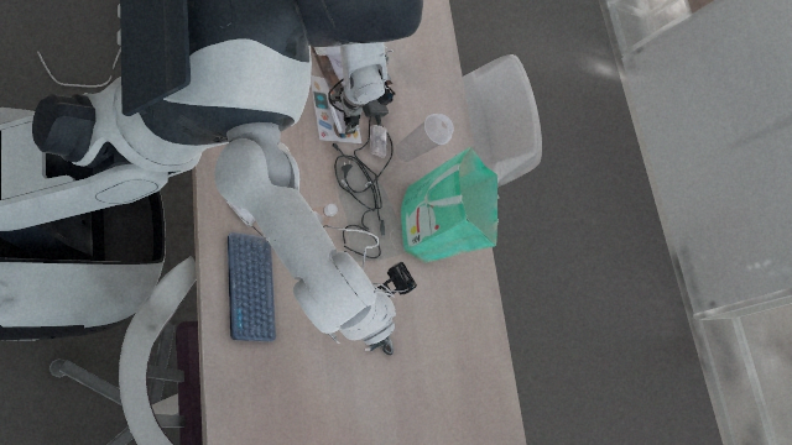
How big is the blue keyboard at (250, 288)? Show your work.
Real size ≈ 26.7 cm
Opposite edges: (248, 234), (253, 341)
Size in pixels = √((253 - 248)² + (341 - 234)²) = 107 px
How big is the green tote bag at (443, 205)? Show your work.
Real size ≈ 28.7 cm
Opposite edges: (400, 216), (497, 193)
Size in pixels = √((497 - 400)² + (216 - 193)²) = 100 px
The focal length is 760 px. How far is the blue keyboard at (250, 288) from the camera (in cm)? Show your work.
Distance = focal length · real size / size in pixels = 760 · 26.7 / 107 = 189.6 cm
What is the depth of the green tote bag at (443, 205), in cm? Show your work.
Distance = focal length · real size / size in pixels = 760 · 28.7 / 100 = 218.1 cm
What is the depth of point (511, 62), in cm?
258.9
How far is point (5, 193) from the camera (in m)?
1.745
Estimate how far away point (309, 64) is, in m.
1.447
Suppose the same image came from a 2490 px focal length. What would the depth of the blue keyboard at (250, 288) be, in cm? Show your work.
Distance = focal length · real size / size in pixels = 2490 · 26.7 / 107 = 621.3 cm
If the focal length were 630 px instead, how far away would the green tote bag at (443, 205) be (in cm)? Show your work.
Distance = focal length · real size / size in pixels = 630 · 28.7 / 100 = 180.8 cm
